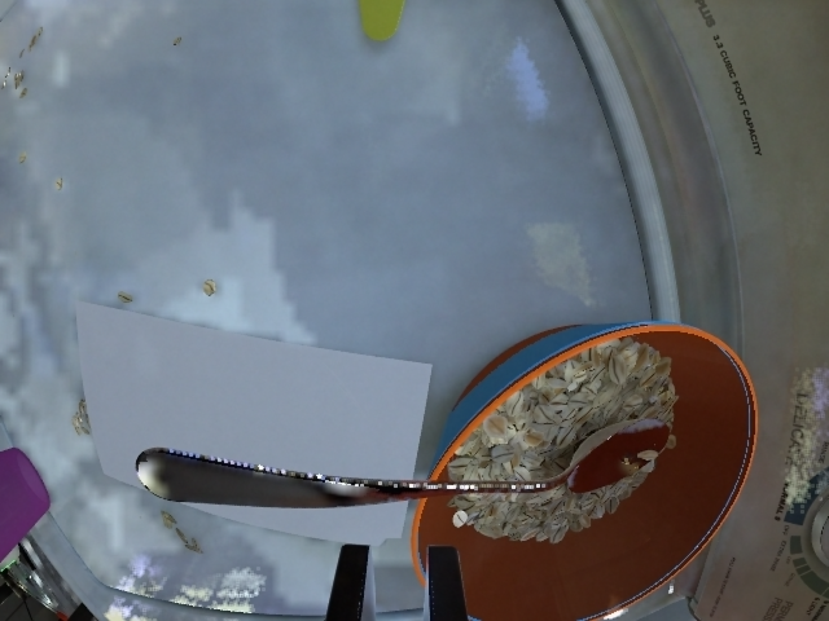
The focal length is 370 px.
Q: How far do I shift left or right to line up with the rolled oats at pixel x=483, y=522? Roughly is fine.
A: I need to move sideways to line up with the rolled oats at pixel x=483, y=522, and the move is 1 inch right.
Q: How far do I shift left or right to line up with the bowl at pixel x=523, y=364? Roughly is fine.
A: I need to move sideways to line up with the bowl at pixel x=523, y=364, and the move is 1 inch right.
Q: How far do I shift left or right to line up with the metal spoon at pixel x=597, y=470? Roughly is fine.
A: I need to move sideways to line up with the metal spoon at pixel x=597, y=470, and the move is 3 inches right.
Q: How far do I shift left or right to line up with the spot at pixel x=803, y=352? Roughly is fine.
A: I need to move sideways to line up with the spot at pixel x=803, y=352, and the move is 5 inches right.
